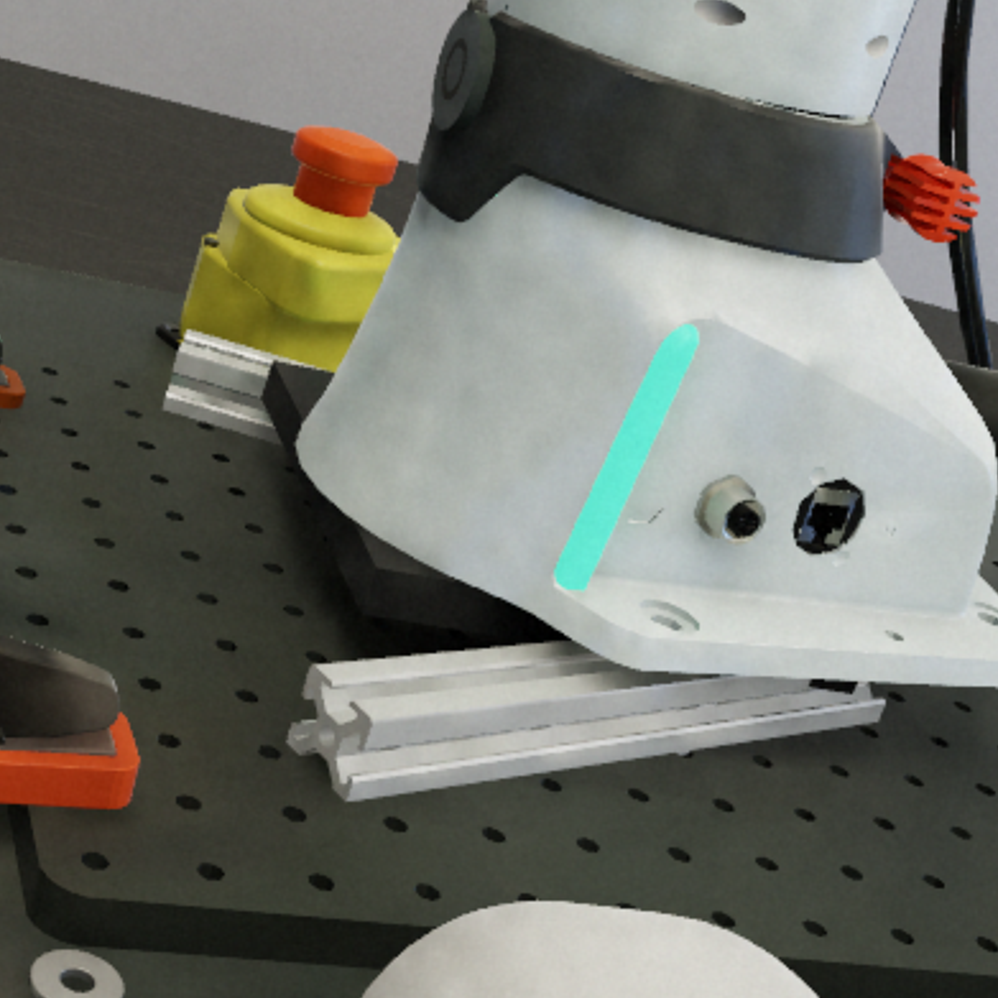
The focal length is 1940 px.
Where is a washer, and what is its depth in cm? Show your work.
Pixel: (103, 981)
Endpoints: (28, 983), (121, 983)
Size in the image = 121 - 28 = 93 px
Actual size ≈ 1.9 cm
Distance = focal length × actual size / size in the image = 1940 × 1.9 / 93 = 39.6 cm
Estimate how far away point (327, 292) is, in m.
0.700
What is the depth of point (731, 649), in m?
0.507
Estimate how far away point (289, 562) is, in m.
0.571
